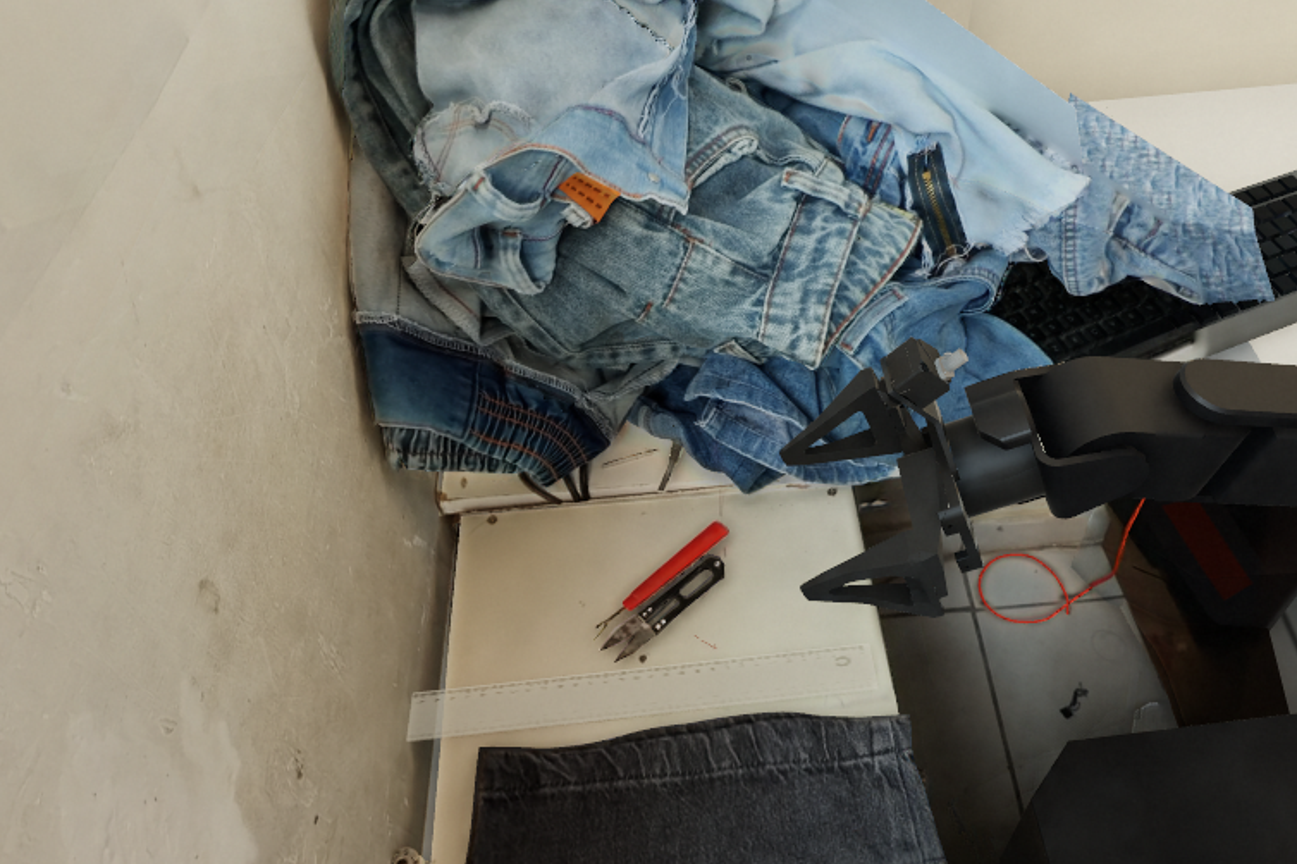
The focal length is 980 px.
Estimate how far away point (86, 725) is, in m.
0.318
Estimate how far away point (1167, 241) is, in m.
0.728
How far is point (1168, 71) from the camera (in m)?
1.028
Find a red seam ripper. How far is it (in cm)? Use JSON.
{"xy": [682, 563], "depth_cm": 68.5}
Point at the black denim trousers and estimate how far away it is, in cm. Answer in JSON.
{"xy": [786, 808], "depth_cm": 58.4}
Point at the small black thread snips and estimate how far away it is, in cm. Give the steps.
Pixel: (716, 565)
Edge pixels: (623, 641), (722, 561)
Span in the image = √((722 - 623)² + (641 - 561)²) = 127 px
Physical span ≈ 9.0 cm
Depth = focal length × physical span / span in the image = 980 × 9.0 / 127 = 69.4 cm
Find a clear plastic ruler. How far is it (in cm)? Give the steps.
Pixel: (510, 699)
Edge pixels: (409, 717), (873, 665)
Span in the image = √((873 - 409)² + (717 - 665)²) = 467 px
Physical span ≈ 30.3 cm
Depth = focal length × physical span / span in the image = 980 × 30.3 / 467 = 63.6 cm
